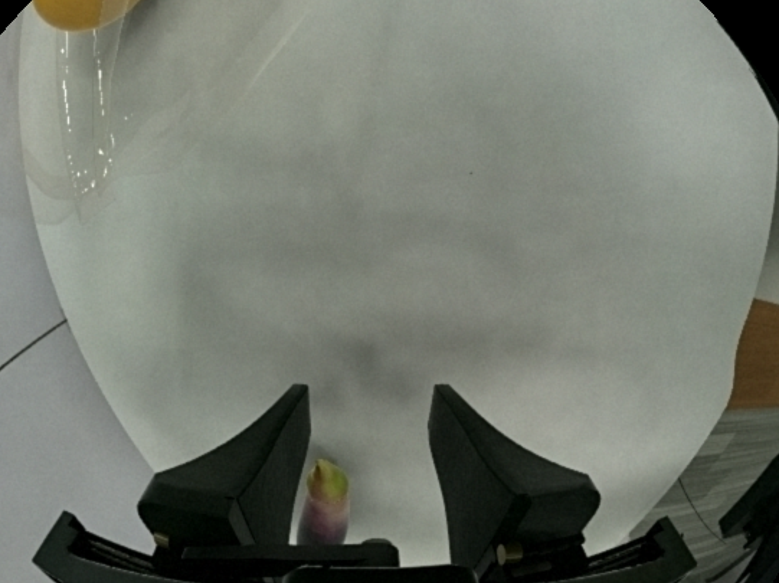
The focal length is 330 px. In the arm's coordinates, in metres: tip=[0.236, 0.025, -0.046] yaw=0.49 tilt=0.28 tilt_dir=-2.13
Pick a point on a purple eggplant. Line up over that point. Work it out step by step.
Purple eggplant: at (333, 482)
Spot straight below the gripper: (394, 337)
Error right in the image ≈ -0.027 m
Error up in the image ≈ -0.098 m
Image right, in the arm's axes = (cos(yaw), sin(yaw)) = (cos(0.49), sin(0.49)) = (0.882, 0.471)
Image up, in the arm's axes = (-sin(yaw), cos(yaw)) = (-0.471, 0.882)
Move = error right · image right + error up · image up = -0.027 · (0.882, 0.471) + (-0.098) · (-0.471, 0.882) = (0.022, -0.099) m
Target = tip + move = (0.236, 0.025) + (0.022, -0.099) = (0.258, -0.074) m
Distance to move = √(0.022² + (-0.099)²) = 0.101 m
Already lined up (within 0.02 m)? 0.101 ≥ 0.02, so no
